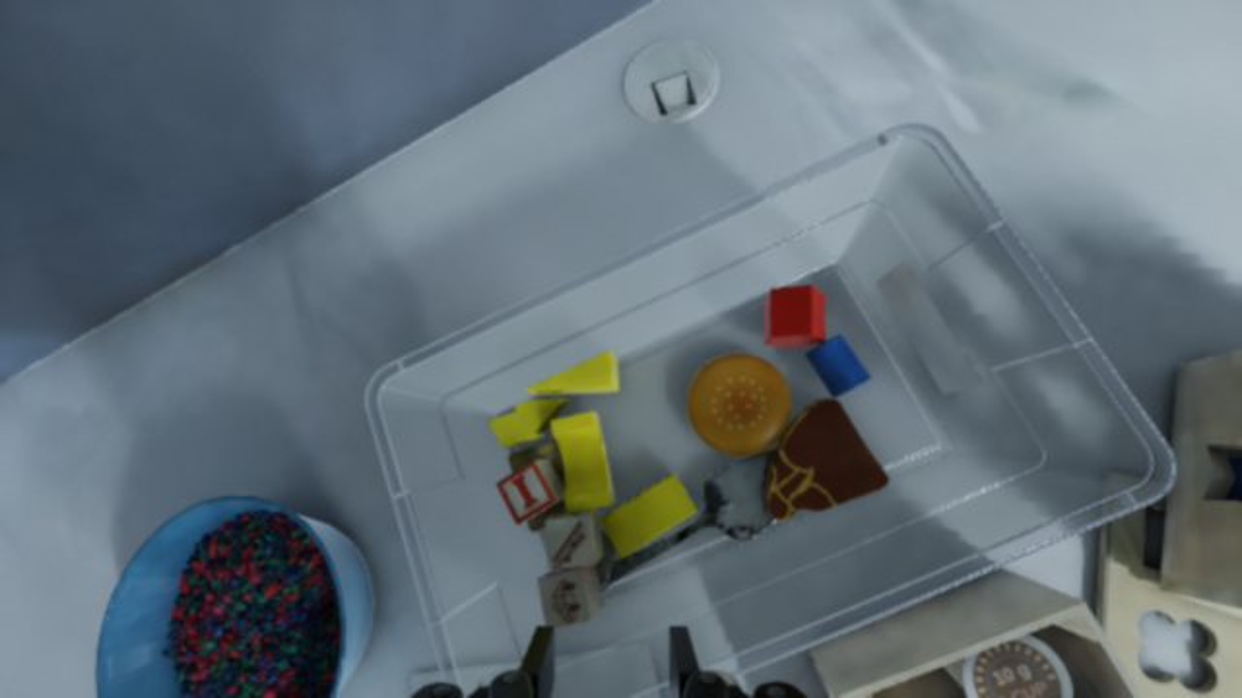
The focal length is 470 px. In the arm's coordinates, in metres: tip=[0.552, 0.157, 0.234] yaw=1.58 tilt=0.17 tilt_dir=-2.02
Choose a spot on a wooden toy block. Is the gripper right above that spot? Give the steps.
Wooden toy block: pixel (569, 549)
Going straight down, the gripper lands at: (647, 562)
Gap right in the image ≈ -0.045 m
Gap up in the image ≈ 0.014 m
Image right, in the arm's axes = (cos(yaw), sin(yaw)) = (cos(1.58), sin(1.58)) = (-0.009, 1.000)
Image up, in the arm's axes = (-sin(yaw), cos(yaw)) = (-1.000, -0.009)
Move = gap right × image right + gap up × image up = -0.045 × (-0.009, 1.000) + 0.014 × (-1.000, -0.009) = (-0.014, -0.045) m
New position = tip + move = (0.552, 0.157) + (-0.014, -0.045) = (0.538, 0.112) m
Distance to move = √((-0.014)² + (-0.045)²) = 0.047 m
Lined up (within 0.02 m)? 0.047 ≥ 0.02, so no
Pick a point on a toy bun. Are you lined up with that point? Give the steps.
Toy bun: pixel (738, 413)
Going straight down, the gripper lands at: (647, 562)
Gap right in the image ≈ 0.063 m
Gap up in the image ≈ 0.098 m
Image right, in the arm's axes = (cos(yaw), sin(yaw)) = (cos(1.58), sin(1.58)) = (-0.009, 1.000)
Image up, in the arm's axes = (-sin(yaw), cos(yaw)) = (-1.000, -0.009)
Move = gap right × image right + gap up × image up = 0.063 × (-0.009, 1.000) + 0.098 × (-1.000, -0.009) = (-0.099, 0.062) m
New position = tip + move = (0.552, 0.157) + (-0.099, 0.062) = (0.453, 0.219) m
Distance to move = √((-0.099)² + 0.062²) = 0.117 m
Lined up (within 0.02 m)? 0.117 ≥ 0.02, so no
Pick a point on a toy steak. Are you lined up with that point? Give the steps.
Toy steak: pixel (814, 441)
Going straight down, the gripper lands at: (647, 562)
Gap right in the image ≈ 0.111 m
Gap up in the image ≈ 0.081 m
Image right, in the arm's axes = (cos(yaw), sin(yaw)) = (cos(1.58), sin(1.58)) = (-0.009, 1.000)
Image up, in the arm's axes = (-sin(yaw), cos(yaw)) = (-1.000, -0.009)
Move = gap right × image right + gap up × image up = 0.111 × (-0.009, 1.000) + 0.081 × (-1.000, -0.009) = (-0.082, 0.110) m
New position = tip + move = (0.552, 0.157) + (-0.082, 0.110) = (0.470, 0.267) m
Distance to move = √((-0.082)² + 0.110²) = 0.137 m
Lined up (within 0.02 m)? 0.137 ≥ 0.02, so no
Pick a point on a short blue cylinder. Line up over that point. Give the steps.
Short blue cylinder: pixel (839, 359)
Going straight down, the gripper lands at: (647, 562)
Gap right in the image ≈ 0.126 m
Gap up in the image ≈ 0.132 m
Image right, in the arm's axes = (cos(yaw), sin(yaw)) = (cos(1.58), sin(1.58)) = (-0.009, 1.000)
Image up, in the arm's axes = (-sin(yaw), cos(yaw)) = (-1.000, -0.009)
Move = gap right × image right + gap up × image up = 0.126 × (-0.009, 1.000) + 0.132 × (-1.000, -0.009) = (-0.133, 0.125) m
New position = tip + move = (0.552, 0.157) + (-0.133, 0.125) = (0.419, 0.282) m
Distance to move = √((-0.133)² + 0.125²) = 0.183 m
Already lined up (within 0.02 m)? 0.183 ≥ 0.02, so no
